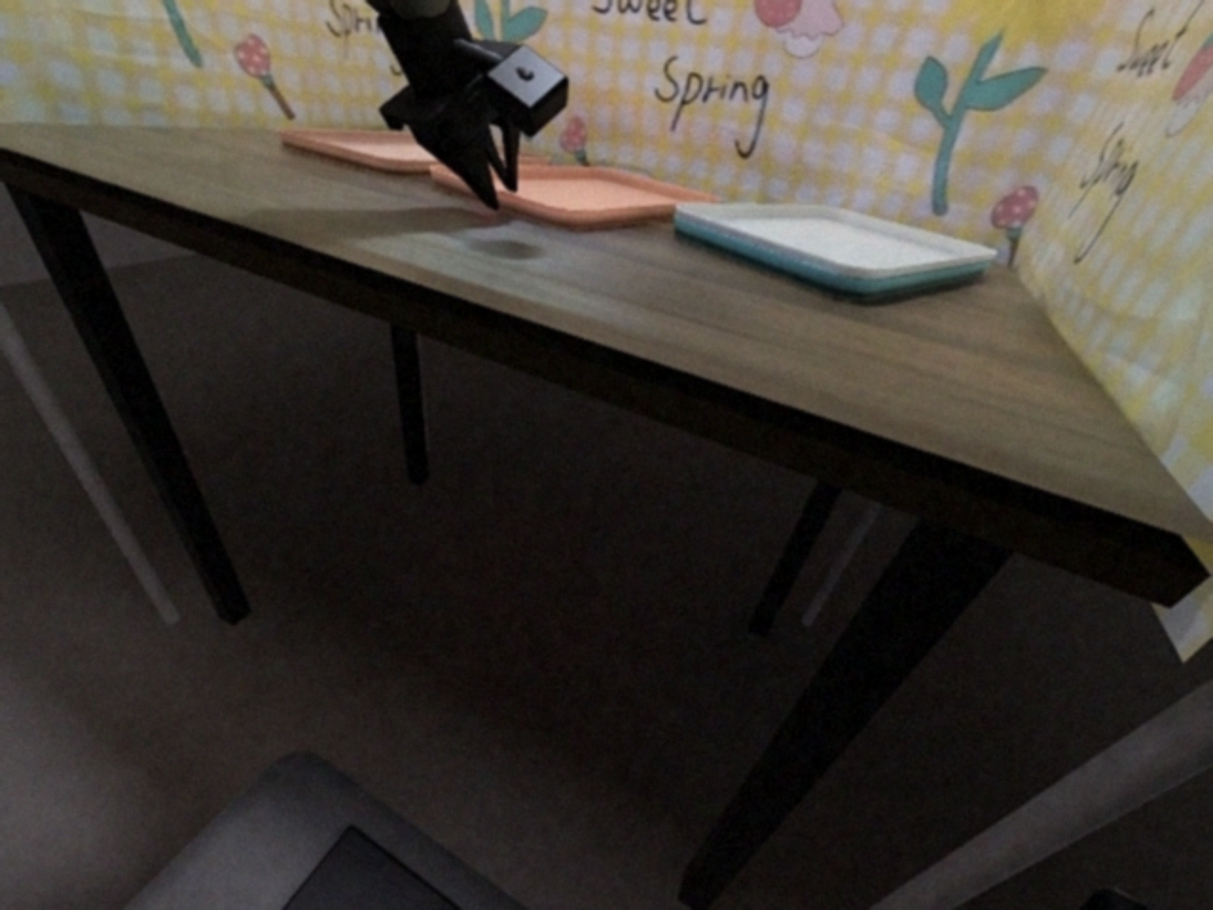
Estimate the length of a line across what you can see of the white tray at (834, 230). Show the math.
Physical size ≈ 24.3 cm
Opposite edges: (688, 202), (945, 267)
Size in pixels = √((945 − 688)² + (267 − 202)²) = 265 px
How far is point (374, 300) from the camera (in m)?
0.318
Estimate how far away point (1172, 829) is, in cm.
82.3
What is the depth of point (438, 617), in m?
0.960
